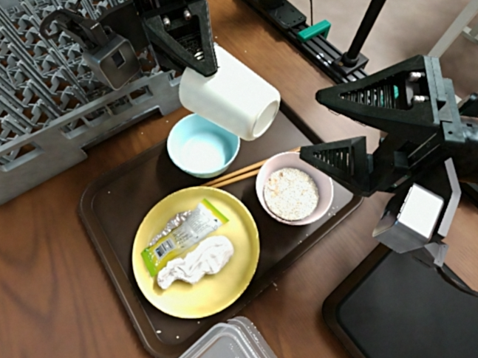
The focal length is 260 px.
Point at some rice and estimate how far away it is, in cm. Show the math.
Location: (279, 191)
Opposite edges: (266, 182), (315, 206)
Size in pixels = √((315 - 266)² + (206 - 182)²) = 55 px
Physical size ≈ 8.9 cm
Distance = focal length · physical size / size in pixels = 260 · 8.9 / 55 = 42.1 cm
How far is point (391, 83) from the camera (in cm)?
20.4
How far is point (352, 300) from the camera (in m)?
0.35
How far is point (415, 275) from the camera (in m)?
0.36
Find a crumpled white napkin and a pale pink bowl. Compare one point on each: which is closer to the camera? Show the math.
Crumpled white napkin: pixel (193, 263), depth ≈ 37.5 cm
Pale pink bowl: pixel (281, 162), depth ≈ 44.9 cm
Depths: 37.5 < 44.9
Answer: crumpled white napkin
